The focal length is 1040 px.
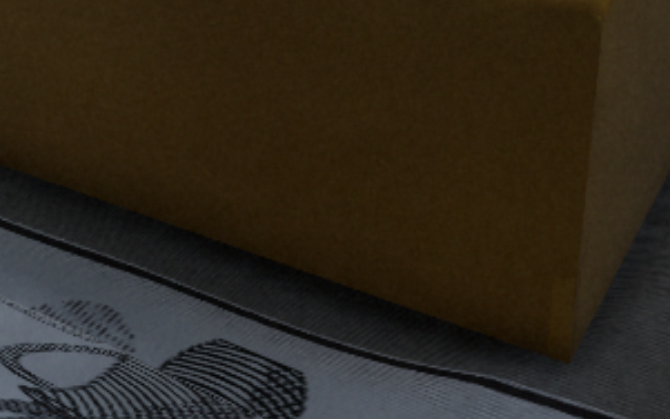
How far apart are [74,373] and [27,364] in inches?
0.51

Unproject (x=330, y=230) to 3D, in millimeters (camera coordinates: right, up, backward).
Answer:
(-1, -7, -328)

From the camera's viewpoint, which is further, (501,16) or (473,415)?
(473,415)

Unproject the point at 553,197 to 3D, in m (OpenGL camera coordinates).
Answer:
(0.056, 0.003, -0.273)

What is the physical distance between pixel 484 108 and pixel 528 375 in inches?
3.39

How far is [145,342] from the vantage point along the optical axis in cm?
32.8

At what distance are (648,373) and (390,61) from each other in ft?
0.39

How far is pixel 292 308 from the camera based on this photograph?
1.136ft

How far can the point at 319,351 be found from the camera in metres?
0.32

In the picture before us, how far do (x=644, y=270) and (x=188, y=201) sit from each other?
15.3cm

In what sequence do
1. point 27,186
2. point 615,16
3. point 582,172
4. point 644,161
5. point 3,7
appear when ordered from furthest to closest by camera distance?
point 27,186 > point 3,7 > point 644,161 > point 582,172 > point 615,16

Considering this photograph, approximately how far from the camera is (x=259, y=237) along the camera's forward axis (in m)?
0.35

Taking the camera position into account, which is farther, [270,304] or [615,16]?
[270,304]

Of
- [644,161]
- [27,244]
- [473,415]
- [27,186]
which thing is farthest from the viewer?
[27,186]

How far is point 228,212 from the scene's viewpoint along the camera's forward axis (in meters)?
0.35

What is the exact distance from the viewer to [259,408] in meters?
0.30

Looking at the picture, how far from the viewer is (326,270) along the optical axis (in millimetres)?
342

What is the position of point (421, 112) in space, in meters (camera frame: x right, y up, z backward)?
(0.023, 0.026, -0.277)

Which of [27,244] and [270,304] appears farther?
[27,244]

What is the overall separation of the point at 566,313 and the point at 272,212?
9.9 cm

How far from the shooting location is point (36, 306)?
34.5 cm

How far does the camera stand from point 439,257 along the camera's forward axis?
1.014ft

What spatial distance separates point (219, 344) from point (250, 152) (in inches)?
2.40
